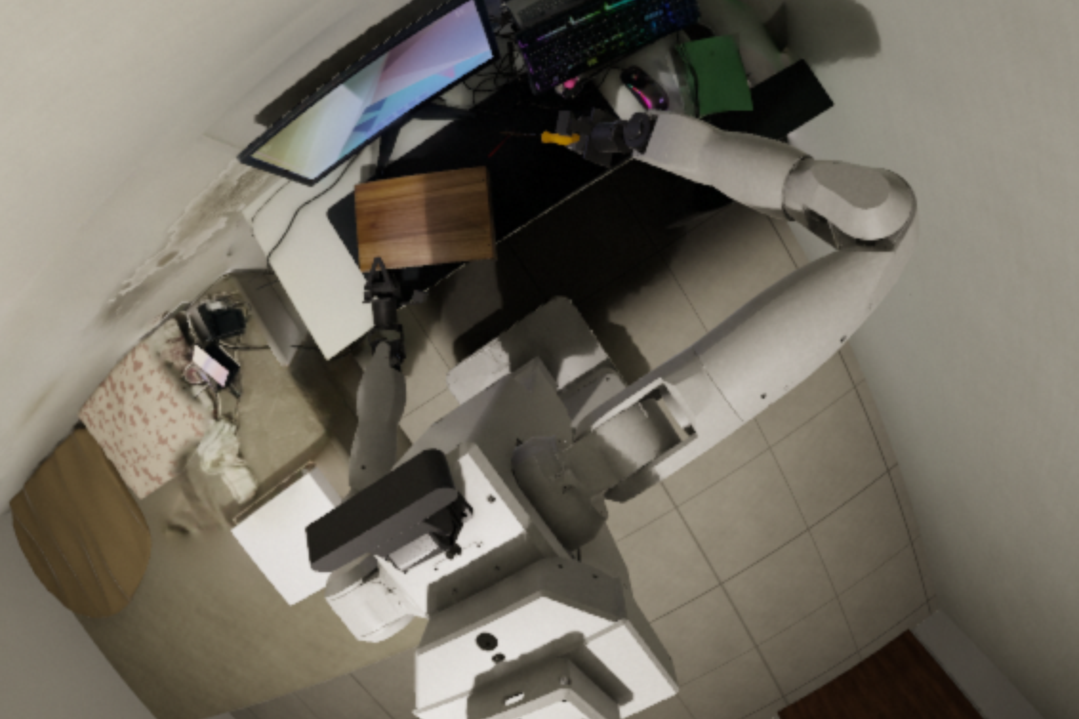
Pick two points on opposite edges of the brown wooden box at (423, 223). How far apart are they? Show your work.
Actual size ≈ 20.5 cm
Edge pixels: (418, 175), (428, 264)
Size in pixels = √((428 − 418)² + (264 − 175)²) = 90 px
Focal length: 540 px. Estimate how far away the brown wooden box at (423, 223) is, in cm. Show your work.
Depth = focal length × actual size / size in pixels = 540 × 20.5 / 90 = 123.0 cm
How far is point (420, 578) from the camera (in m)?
0.586
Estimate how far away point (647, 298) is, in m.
1.925
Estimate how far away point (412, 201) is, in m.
1.164
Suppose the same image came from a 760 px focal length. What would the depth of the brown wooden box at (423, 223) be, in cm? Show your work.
Depth = focal length × actual size / size in pixels = 760 × 20.5 / 90 = 173.1 cm
